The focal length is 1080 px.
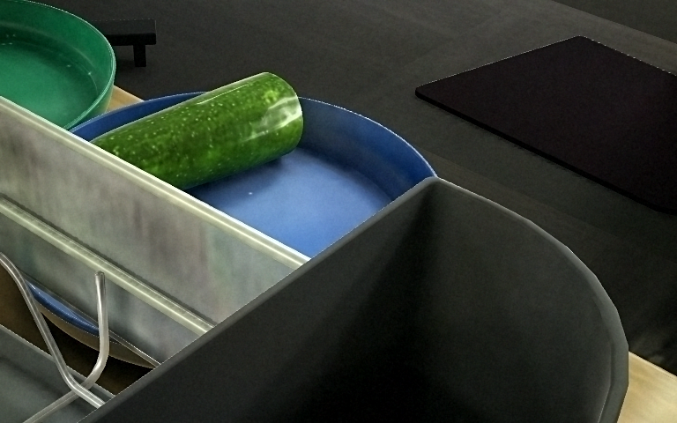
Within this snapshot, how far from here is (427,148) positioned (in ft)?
6.43

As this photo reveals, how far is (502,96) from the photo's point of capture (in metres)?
2.10

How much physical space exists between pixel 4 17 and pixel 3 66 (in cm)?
4.2

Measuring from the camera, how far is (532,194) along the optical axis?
1853 mm

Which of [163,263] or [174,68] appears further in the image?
[174,68]

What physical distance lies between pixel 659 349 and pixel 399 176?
3.772ft

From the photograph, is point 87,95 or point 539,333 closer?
point 539,333

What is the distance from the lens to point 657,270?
1.69m

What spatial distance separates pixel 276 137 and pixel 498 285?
289mm

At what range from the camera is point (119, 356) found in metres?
0.39

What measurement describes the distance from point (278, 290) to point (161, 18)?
2246 mm

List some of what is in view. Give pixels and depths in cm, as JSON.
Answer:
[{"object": "zucchini", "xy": [203, 140], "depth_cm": 47.4}]

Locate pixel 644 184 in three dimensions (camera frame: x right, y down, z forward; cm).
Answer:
(53.2, -4.7, 186.9)

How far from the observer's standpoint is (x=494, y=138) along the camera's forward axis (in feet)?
6.55

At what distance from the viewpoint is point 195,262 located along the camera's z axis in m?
0.29

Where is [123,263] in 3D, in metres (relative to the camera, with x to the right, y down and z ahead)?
(-0.063, 0.015, 0.315)

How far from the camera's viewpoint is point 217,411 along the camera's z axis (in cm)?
18.6

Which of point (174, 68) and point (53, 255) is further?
point (174, 68)
